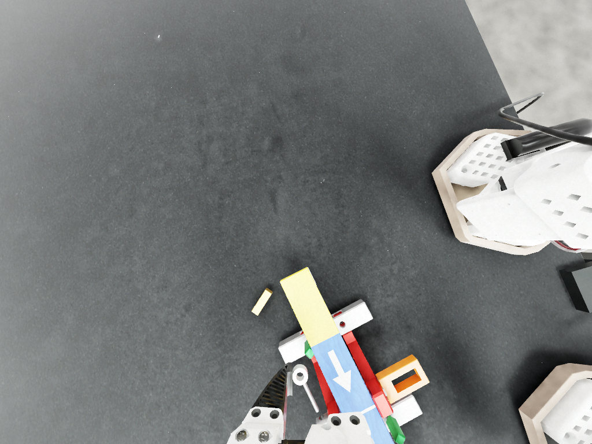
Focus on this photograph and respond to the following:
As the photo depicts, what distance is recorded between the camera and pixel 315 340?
5.60 inches

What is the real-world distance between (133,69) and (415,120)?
350mm

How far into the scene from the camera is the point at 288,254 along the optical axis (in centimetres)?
19.3

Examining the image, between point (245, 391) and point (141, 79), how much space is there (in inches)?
14.88

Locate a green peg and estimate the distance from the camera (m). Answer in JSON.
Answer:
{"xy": [396, 430], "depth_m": 0.150}

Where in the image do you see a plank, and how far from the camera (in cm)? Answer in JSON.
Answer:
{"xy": [303, 295], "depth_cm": 14.6}

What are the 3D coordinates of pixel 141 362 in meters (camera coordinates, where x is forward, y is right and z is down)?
(0.185, -0.161, 0.146)

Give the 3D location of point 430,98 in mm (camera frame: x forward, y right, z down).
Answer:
(208, 158, -144)

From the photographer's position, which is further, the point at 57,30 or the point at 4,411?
the point at 57,30

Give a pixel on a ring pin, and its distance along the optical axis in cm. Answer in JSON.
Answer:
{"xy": [295, 379], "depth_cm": 14.4}

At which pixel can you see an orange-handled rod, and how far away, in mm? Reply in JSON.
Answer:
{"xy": [384, 380], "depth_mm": 142}

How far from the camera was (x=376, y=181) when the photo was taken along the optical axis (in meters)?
0.20

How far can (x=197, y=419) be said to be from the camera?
17.8cm

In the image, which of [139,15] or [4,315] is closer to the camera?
[4,315]

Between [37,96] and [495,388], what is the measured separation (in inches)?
24.05

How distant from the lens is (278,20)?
22.4 centimetres

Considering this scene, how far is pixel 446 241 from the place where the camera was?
190mm

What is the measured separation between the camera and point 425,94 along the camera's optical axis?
20.8cm

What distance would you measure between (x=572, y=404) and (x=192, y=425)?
1.116 ft

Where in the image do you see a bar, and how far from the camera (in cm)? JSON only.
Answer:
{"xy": [350, 313], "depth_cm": 17.4}

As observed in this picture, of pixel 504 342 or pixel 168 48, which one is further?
pixel 168 48

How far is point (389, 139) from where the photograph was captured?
0.20 metres
